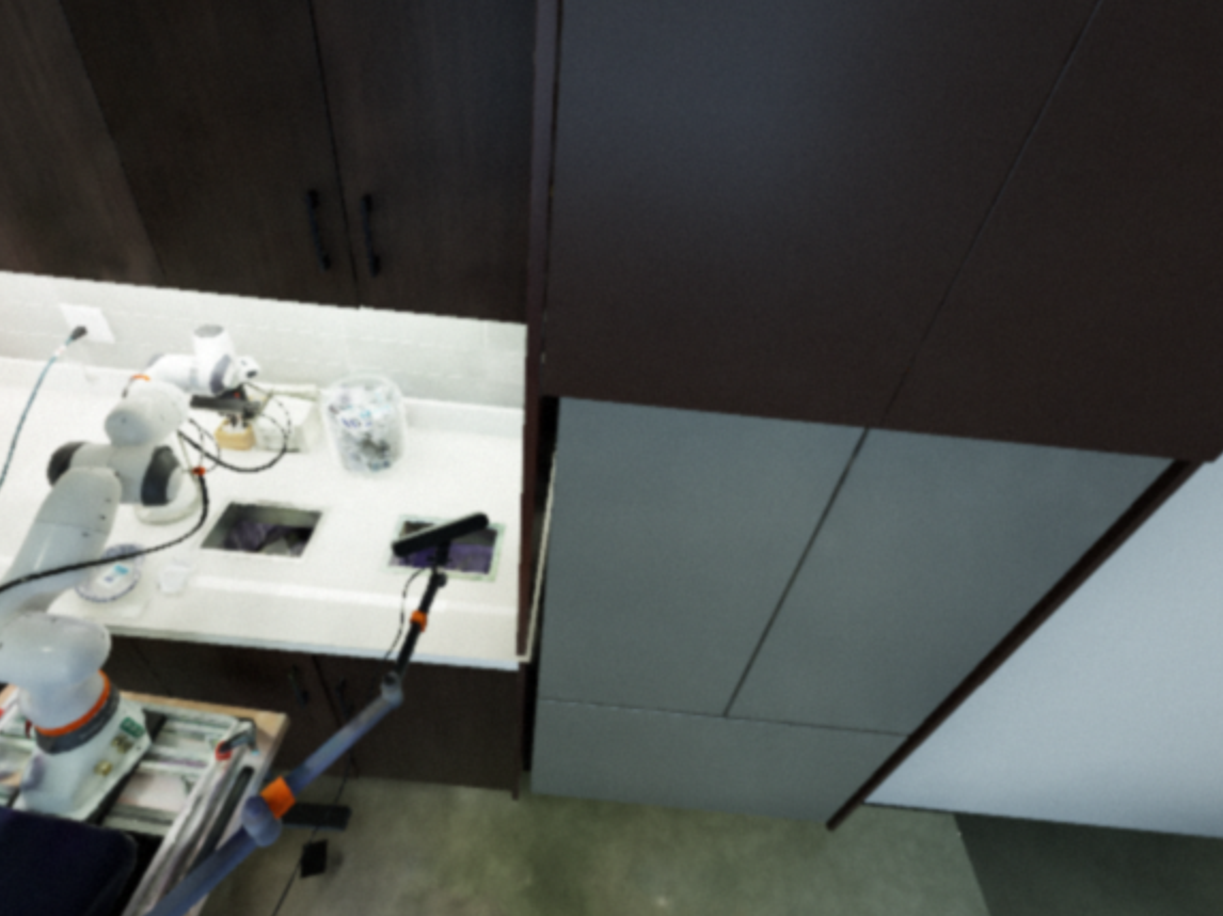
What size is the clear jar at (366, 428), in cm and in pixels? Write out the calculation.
Physical span ≈ 30.4 cm
Opposite edges: (354, 369), (376, 476)
Apparent span = √((376 − 354)² + (476 − 369)²) = 109 px
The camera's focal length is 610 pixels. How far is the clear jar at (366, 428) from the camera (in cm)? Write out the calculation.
Depth = focal length × physical span / apparent span = 610 × 30.4 / 109 = 170.1 cm
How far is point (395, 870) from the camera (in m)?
1.74
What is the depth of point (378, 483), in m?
1.72
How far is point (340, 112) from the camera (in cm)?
104.3
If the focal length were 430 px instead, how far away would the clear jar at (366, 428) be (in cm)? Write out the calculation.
Depth = focal length × physical span / apparent span = 430 × 30.4 / 109 = 119.9 cm
